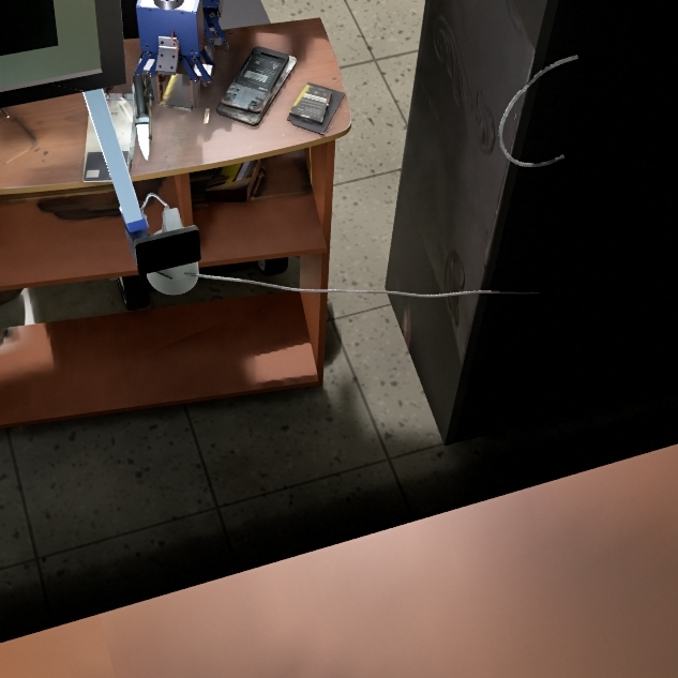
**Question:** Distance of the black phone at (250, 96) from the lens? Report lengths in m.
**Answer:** 2.04 metres.

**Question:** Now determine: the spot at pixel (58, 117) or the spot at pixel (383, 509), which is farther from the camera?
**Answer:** The spot at pixel (383, 509).

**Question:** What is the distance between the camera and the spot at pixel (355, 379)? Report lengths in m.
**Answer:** 2.69 metres.

